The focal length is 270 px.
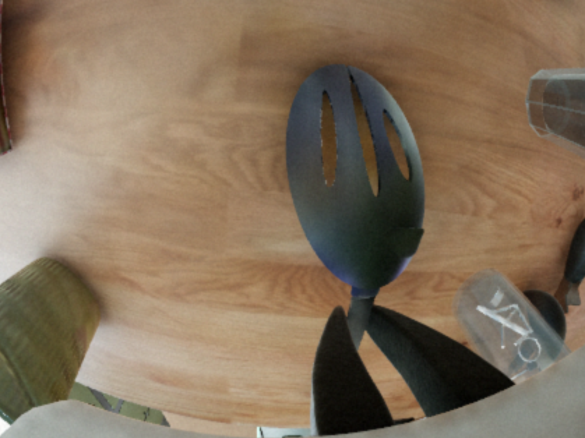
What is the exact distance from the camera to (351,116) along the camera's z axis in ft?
0.349

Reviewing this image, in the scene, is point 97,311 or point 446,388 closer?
point 446,388

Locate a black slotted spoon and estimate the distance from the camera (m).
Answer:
(341,221), 0.103 m

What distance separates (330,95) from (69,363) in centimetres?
25.5

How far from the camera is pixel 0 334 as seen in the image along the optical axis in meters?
0.094

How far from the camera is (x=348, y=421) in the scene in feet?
0.171

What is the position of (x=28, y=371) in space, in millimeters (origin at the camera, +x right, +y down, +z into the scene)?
(-171, 104, 99)

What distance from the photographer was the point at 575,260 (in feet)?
0.603

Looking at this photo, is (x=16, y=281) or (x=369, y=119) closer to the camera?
(x=369, y=119)

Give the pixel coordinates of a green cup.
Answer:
[43, 303]

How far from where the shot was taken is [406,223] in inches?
4.28

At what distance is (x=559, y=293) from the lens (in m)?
0.211

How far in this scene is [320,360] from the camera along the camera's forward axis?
0.084 m

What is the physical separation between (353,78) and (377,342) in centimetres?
12.9

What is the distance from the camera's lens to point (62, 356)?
5.32 inches

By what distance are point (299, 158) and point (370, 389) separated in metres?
0.086

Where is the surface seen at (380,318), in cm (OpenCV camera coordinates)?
(4.3, 4.8, 12.3)

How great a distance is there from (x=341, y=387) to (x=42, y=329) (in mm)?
205

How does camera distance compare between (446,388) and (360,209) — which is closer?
(446,388)
